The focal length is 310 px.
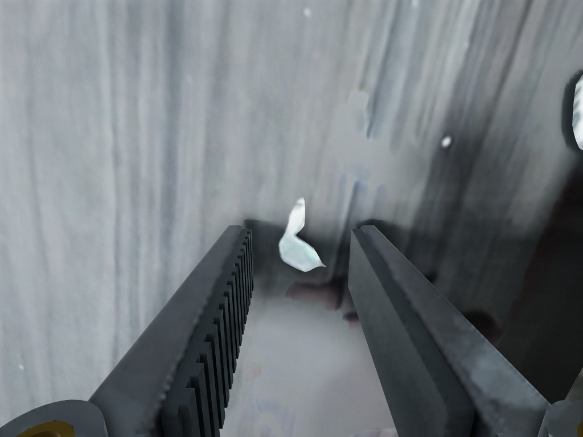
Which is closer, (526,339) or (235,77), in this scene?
(235,77)

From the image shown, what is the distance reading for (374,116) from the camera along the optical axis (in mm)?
96

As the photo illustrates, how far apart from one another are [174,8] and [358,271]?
89 mm

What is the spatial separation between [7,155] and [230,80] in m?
0.076

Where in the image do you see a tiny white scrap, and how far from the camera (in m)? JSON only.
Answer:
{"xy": [304, 258], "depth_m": 0.104}

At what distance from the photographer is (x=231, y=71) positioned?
9.2 centimetres

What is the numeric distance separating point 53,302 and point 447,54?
158 mm

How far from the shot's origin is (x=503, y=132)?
0.319 ft

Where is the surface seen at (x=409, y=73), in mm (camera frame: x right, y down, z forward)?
(35, -43, 92)

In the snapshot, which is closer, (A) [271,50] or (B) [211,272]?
(B) [211,272]

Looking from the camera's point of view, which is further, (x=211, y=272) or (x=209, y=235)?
(x=209, y=235)

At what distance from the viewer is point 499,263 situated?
4.37 inches

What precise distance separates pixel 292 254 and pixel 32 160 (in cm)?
8.9

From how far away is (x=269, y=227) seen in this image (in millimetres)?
107

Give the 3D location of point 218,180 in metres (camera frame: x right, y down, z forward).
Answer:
(-0.024, -0.012, 0.102)

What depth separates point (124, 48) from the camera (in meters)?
0.090

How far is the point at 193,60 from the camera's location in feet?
0.299

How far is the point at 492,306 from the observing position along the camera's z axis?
11.6 centimetres
